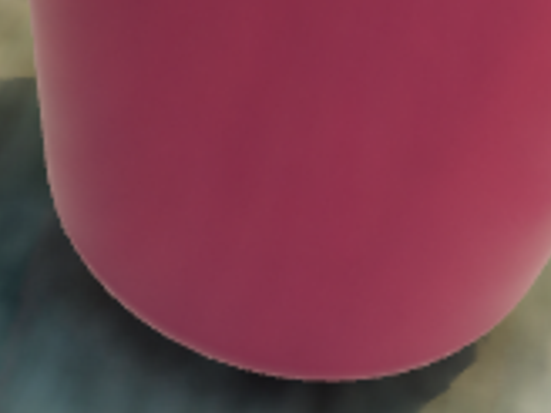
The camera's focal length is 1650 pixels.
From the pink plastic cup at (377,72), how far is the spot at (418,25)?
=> 0.6 centimetres
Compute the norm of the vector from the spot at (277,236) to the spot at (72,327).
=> 3.7 centimetres
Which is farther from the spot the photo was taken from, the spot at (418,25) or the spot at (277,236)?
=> the spot at (277,236)
